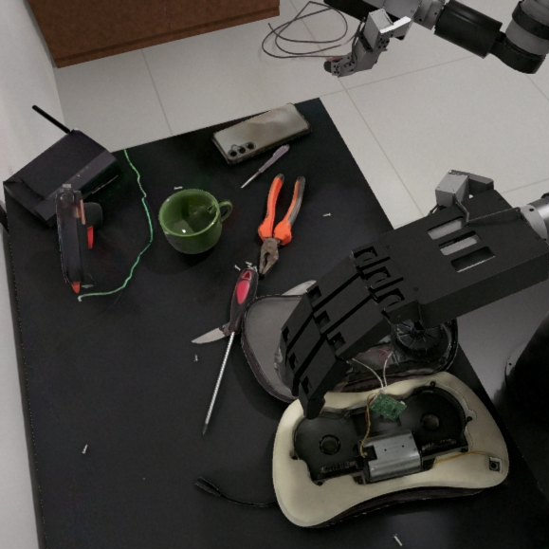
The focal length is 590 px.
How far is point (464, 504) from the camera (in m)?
0.75
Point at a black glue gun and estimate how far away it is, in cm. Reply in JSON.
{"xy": [68, 209], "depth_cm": 87.7}
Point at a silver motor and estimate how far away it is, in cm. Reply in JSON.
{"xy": [406, 456], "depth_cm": 72.3}
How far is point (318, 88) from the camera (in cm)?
241.9
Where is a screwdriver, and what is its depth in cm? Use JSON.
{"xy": [239, 304], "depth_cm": 88.4}
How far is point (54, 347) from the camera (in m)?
0.89
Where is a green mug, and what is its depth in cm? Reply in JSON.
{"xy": [184, 222], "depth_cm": 98.8}
